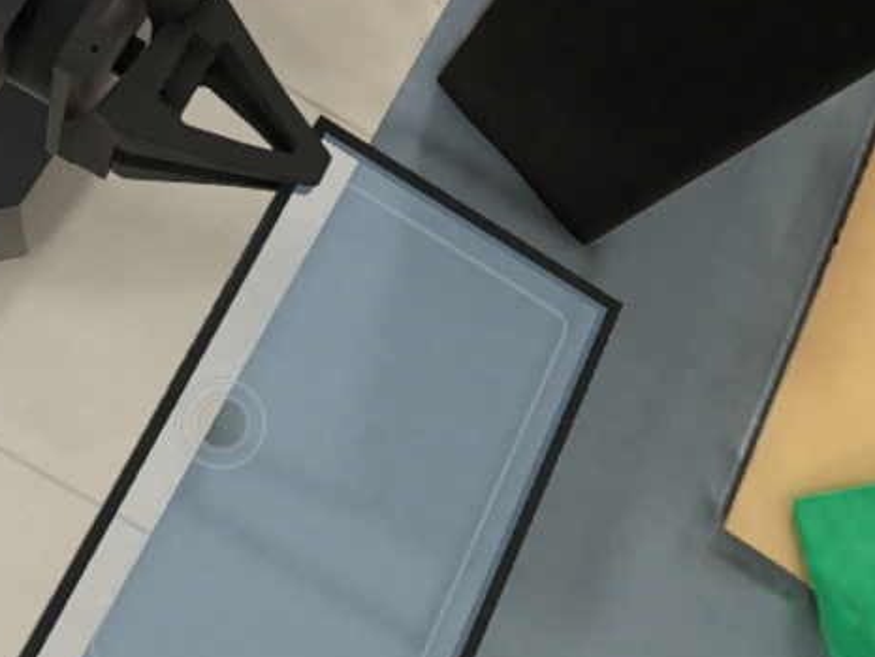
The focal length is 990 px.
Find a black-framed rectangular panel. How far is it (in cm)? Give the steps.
Pixel: (192, 648)
Endpoints: (159, 397), (511, 569)
Size in pixels = √((511 − 159)² + (569 − 397)²) = 392 px
Real size ≈ 15.1 cm
Distance from the camera = focal length × real size ÷ size in pixels = 990 × 15.1 ÷ 392 = 38.1 cm
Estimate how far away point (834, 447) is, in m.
0.590
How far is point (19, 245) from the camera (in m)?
1.185
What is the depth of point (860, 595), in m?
0.566
